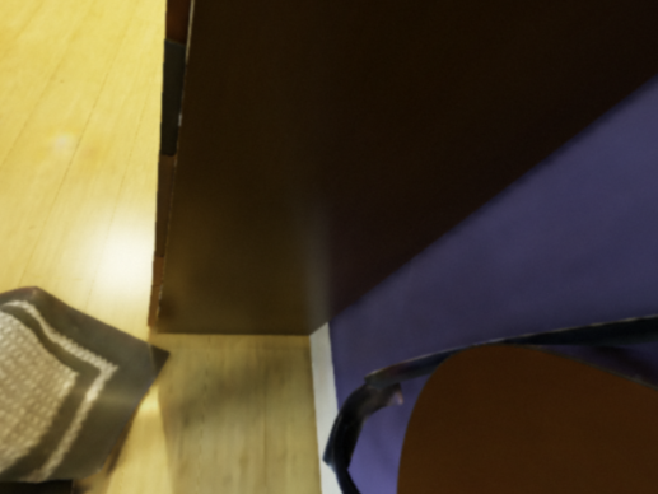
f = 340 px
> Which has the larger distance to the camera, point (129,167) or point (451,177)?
Probably point (129,167).
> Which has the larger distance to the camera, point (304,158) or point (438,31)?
Probably point (304,158).
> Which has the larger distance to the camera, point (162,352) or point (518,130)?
Probably point (162,352).
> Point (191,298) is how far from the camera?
Roughly 649 mm.
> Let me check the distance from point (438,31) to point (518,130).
roughly 158 mm
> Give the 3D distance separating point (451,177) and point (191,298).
I get 501 mm.
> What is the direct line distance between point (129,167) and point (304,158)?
About 859 mm, straight-line.
